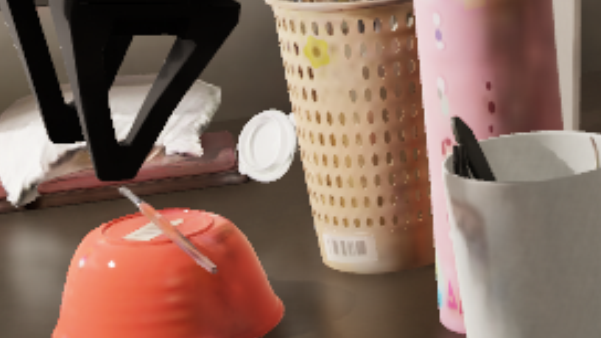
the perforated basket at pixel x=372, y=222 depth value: 109.1 cm.
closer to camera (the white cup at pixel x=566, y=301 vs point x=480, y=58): The white cup at pixel x=566, y=301.
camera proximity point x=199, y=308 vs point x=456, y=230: Point x=456, y=230.
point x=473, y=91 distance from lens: 95.5 cm.
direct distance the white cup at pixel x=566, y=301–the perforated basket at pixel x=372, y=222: 29.1 cm.
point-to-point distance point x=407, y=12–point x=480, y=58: 11.0 cm.
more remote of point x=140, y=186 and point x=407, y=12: Point x=140, y=186.
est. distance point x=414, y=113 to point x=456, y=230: 26.0 cm.
